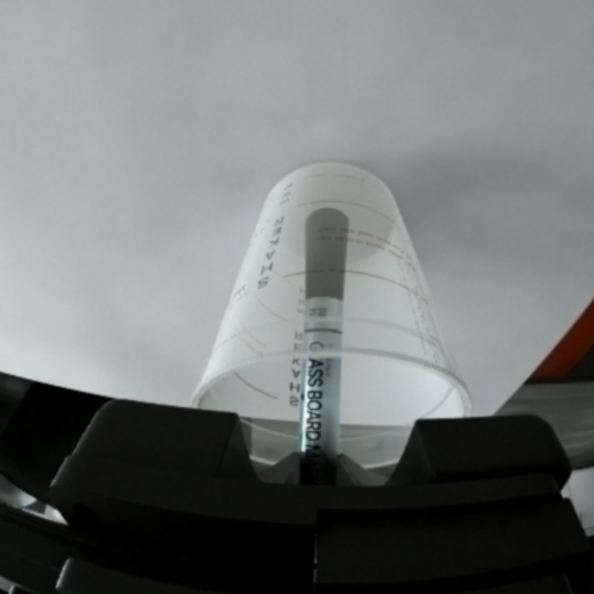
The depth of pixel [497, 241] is 21.2 cm.
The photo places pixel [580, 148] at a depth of 16.2 cm.
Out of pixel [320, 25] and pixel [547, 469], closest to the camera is pixel [547, 469].
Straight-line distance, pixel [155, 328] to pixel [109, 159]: 13.7 cm.
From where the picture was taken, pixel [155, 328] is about 28.8 cm away.
